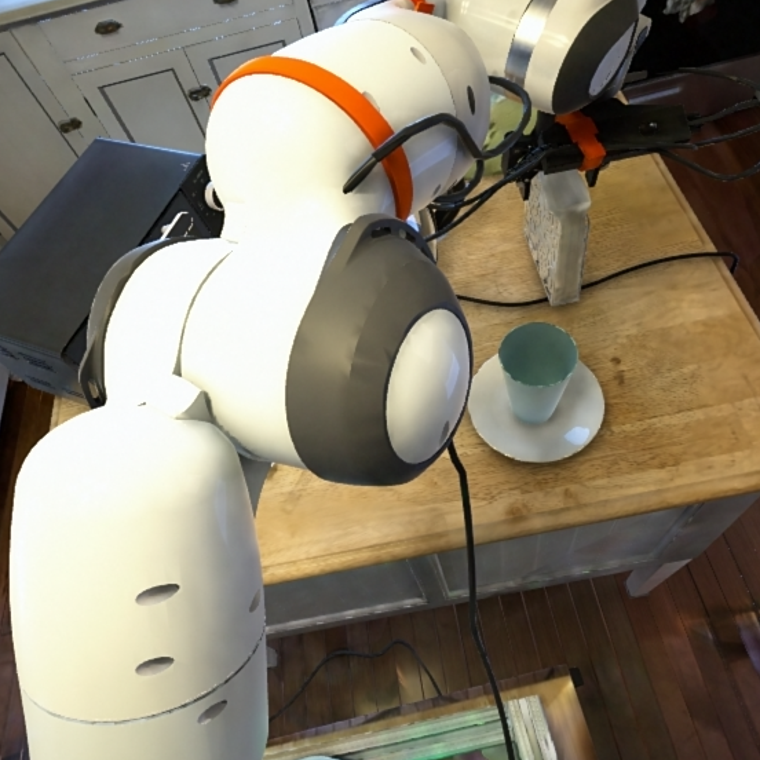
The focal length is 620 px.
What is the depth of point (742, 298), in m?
0.85
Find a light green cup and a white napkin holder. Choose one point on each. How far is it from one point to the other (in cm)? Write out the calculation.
Light green cup: at (532, 347), depth ≈ 76.5 cm
White napkin holder: at (551, 223), depth ≈ 79.8 cm
Gap in the image plane ≈ 16.5 cm
Depth gap = 79.8 − 76.5 = 3.3 cm
Total distance = √(gap in the image plane² + depth gap²) = √(16.5² + 3.3²) = 16.8 cm
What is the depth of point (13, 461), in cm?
201.9
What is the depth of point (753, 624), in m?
1.43
